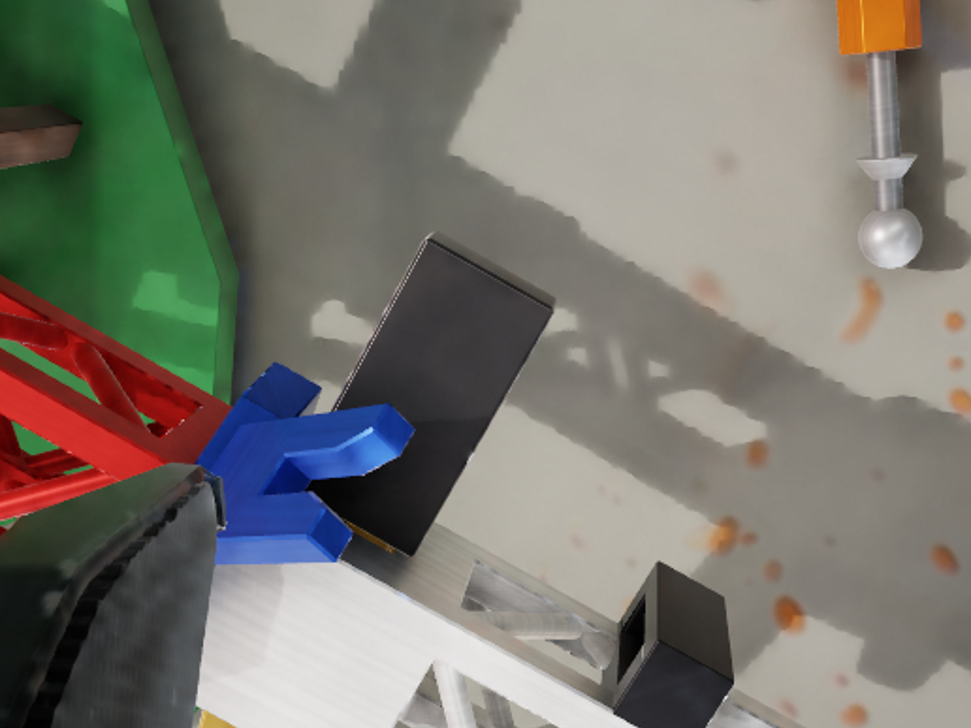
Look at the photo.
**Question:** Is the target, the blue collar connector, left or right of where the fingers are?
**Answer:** left

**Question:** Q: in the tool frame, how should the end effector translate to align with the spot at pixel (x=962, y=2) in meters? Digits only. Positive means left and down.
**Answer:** [-0.058, -0.008]

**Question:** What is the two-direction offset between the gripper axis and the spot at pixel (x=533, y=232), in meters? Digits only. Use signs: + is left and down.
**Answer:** [0.003, 0.026]

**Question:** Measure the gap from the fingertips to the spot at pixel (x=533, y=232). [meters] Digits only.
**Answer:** 0.118

